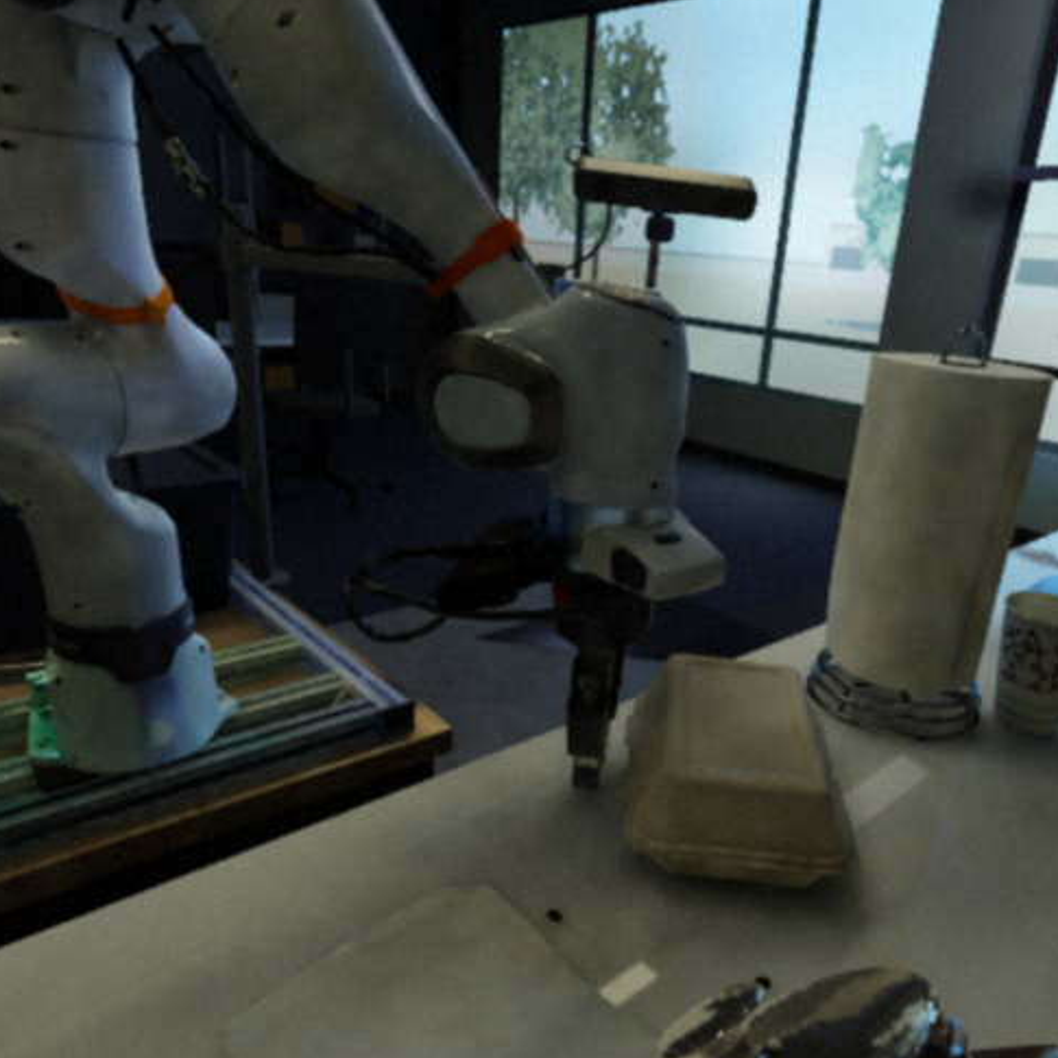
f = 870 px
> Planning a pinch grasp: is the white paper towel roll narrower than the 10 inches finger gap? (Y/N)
Y
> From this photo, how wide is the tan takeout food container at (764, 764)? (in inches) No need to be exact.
6 inches
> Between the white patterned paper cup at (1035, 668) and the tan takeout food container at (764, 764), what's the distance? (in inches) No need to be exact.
14 inches
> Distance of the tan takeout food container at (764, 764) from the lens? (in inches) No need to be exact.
23 inches
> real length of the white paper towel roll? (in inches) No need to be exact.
11 inches
